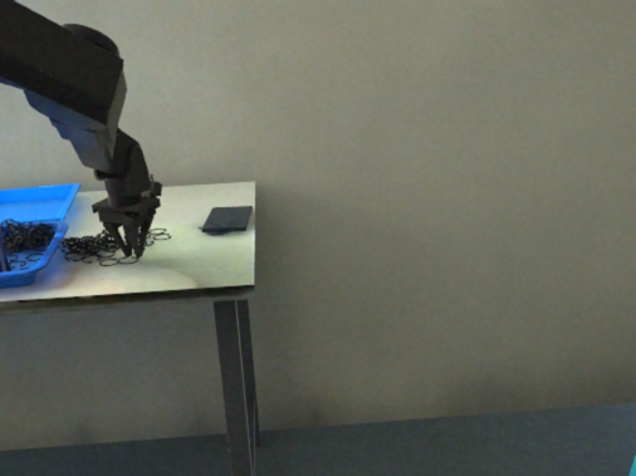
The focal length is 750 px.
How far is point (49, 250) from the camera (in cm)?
133.4
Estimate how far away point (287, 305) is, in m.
2.011
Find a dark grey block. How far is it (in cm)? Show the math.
Location: (219, 217)
Opposite edges: (206, 219), (249, 219)
Size in the image = 249 − 206 = 43 px
True size ≈ 9.1 cm
Distance = focal length × true size / size in the image = 750 × 9.1 / 43 = 158.7 cm
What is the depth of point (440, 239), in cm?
196.6
